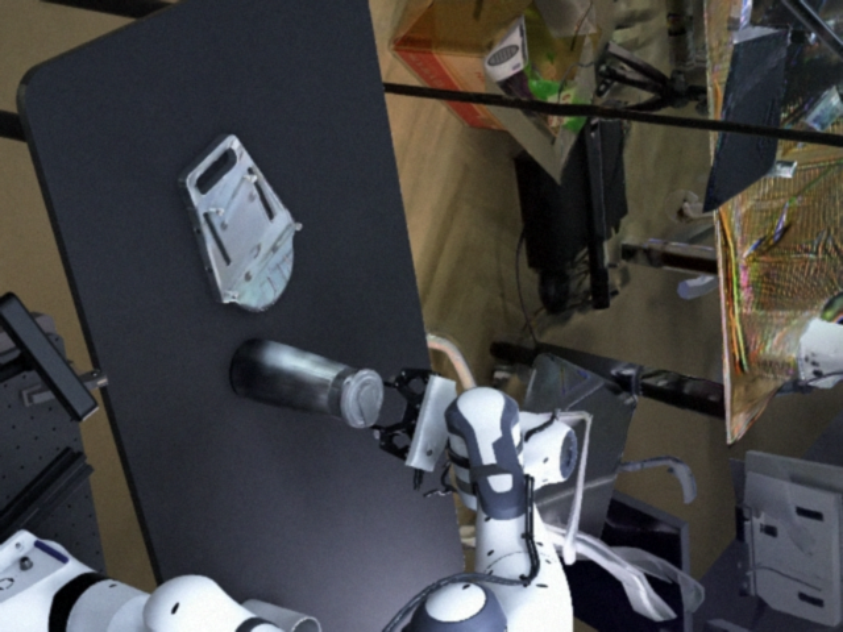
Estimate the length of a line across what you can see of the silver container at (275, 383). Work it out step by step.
Real size: about 9.4 cm
Edge pixels: (283, 409), (300, 349)
Size in the image = sqrt((300 - 283)^2 + (409 - 349)^2) = 62 px
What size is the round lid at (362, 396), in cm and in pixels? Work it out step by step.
Real size: about 8.6 cm
Edge pixels: (353, 426), (370, 370)
Size in the image = sqrt((370 - 353)^2 + (426 - 370)^2) = 59 px
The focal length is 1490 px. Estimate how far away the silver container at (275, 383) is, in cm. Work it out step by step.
Depth = focal length * real size / size in the image = 1490 * 9.4 / 62 = 225.9 cm
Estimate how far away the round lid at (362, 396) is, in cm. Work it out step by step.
Depth = focal length * real size / size in the image = 1490 * 8.6 / 59 = 217.2 cm
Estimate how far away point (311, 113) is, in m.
2.34
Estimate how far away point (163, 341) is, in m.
2.17
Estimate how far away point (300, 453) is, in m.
2.47
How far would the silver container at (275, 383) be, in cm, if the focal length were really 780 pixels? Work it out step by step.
Depth = focal length * real size / size in the image = 780 * 9.4 / 62 = 118.3 cm
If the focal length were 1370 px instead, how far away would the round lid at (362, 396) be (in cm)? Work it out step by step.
Depth = focal length * real size / size in the image = 1370 * 8.6 / 59 = 199.7 cm
